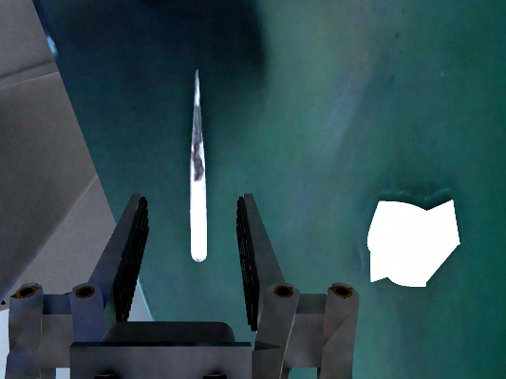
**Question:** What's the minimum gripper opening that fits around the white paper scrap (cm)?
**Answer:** 6.1 cm

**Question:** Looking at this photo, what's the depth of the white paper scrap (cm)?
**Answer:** 29.9 cm

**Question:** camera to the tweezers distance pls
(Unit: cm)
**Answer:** 27.6 cm

